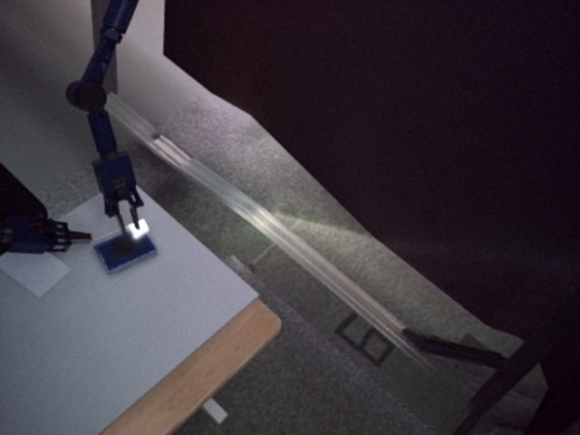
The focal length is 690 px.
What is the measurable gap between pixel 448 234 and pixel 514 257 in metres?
0.24

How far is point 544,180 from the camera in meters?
1.97

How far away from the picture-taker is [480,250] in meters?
2.29

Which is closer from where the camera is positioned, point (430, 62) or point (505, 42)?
point (505, 42)

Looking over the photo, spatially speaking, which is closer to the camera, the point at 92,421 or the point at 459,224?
the point at 92,421

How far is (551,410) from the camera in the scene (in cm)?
202.2

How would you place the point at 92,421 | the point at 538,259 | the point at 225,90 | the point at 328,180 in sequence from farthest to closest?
1. the point at 225,90
2. the point at 328,180
3. the point at 538,259
4. the point at 92,421

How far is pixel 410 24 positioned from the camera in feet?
6.59

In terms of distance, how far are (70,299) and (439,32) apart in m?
1.22

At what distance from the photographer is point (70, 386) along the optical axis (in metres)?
1.52

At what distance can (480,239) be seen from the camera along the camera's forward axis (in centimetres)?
226.1

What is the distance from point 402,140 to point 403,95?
160mm

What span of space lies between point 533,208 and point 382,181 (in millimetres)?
561

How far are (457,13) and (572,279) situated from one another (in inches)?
35.39

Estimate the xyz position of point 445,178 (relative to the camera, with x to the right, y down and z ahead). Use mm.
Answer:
(497, -123, 2217)

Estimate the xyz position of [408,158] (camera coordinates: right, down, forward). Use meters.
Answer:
(0.388, -0.195, 2.279)

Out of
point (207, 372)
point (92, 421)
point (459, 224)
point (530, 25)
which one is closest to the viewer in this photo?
point (92, 421)

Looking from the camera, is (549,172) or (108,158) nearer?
(108,158)

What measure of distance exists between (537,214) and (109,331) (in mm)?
1260

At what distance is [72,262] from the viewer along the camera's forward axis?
170.3 centimetres

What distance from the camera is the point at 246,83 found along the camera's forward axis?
9.158ft

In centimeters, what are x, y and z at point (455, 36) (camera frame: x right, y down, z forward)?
(45.5, -49.7, 190.7)

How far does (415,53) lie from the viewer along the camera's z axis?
2047mm
